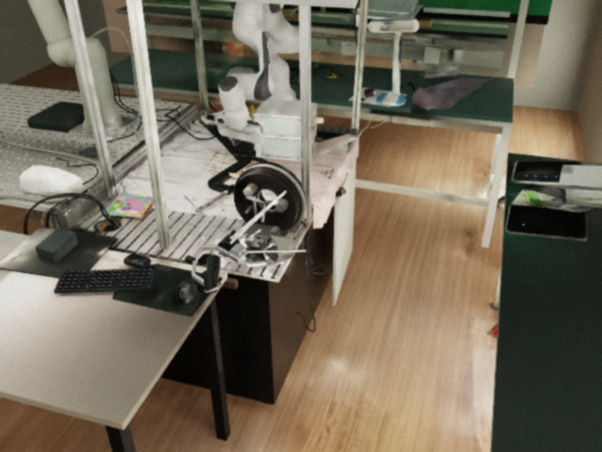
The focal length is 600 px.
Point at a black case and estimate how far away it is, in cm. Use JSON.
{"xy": [72, 116], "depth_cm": 266.6}
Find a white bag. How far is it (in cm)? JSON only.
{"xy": [31, 184], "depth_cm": 211.3}
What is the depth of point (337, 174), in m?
2.424
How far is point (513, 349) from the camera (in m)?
1.553
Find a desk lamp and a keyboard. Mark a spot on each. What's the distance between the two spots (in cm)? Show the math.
Desk lamp: at (384, 24), depth ≈ 289.3 cm
Keyboard: at (92, 282), depth ≈ 179.4 cm
Difference across the image ≈ 153.3 cm
Depth difference = 289.3 - 179.4 = 109.9 cm
Straight-line distance = √(difference across the image² + depth difference²) = √(153.3² + 109.9²) = 188.6 cm
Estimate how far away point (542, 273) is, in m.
1.825
